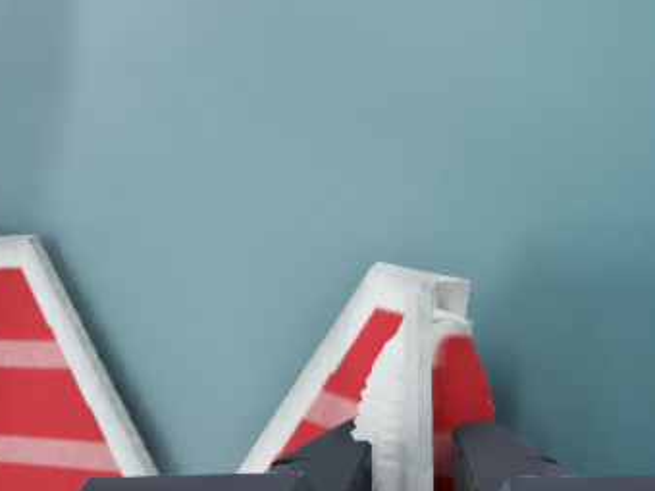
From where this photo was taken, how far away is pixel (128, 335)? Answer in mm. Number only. 311
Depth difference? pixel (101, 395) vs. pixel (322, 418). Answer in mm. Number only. 64
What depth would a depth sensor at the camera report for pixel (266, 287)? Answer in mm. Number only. 286
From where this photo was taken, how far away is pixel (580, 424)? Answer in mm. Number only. 243
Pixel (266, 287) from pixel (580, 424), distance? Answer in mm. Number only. 83
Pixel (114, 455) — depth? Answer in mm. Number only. 306
